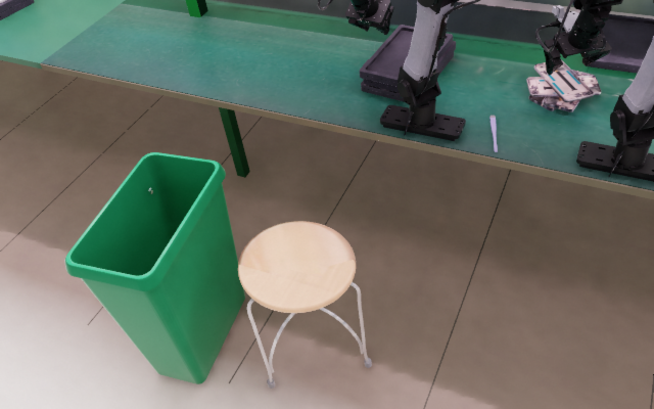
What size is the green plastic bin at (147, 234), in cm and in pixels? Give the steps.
Actual size ≈ 45.9 cm
Edges: (124, 332), (225, 201)
Size in pixels = sqrt((225 - 124)^2 + (332 - 201)^2) = 165 px
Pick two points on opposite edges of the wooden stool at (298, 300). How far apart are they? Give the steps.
Actual size ≈ 29.9 cm
Edges: (247, 311), (359, 288)
Size in pixels = sqrt((359 - 247)^2 + (311 - 288)^2) = 114 px
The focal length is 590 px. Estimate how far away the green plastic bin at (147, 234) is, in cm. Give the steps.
Depth = focal length * actual size / size in pixels = 590 * 45.9 / 165 = 164.1 cm
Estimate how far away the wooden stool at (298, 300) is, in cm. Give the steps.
Depth = focal length * actual size / size in pixels = 590 * 29.9 / 114 = 154.7 cm
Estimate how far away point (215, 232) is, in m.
1.70
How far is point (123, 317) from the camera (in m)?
1.59
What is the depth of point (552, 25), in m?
1.40
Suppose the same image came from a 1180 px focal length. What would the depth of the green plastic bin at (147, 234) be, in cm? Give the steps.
Depth = focal length * actual size / size in pixels = 1180 * 45.9 / 165 = 328.3 cm
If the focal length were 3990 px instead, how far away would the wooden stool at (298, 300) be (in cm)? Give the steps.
Depth = focal length * actual size / size in pixels = 3990 * 29.9 / 114 = 1046.5 cm
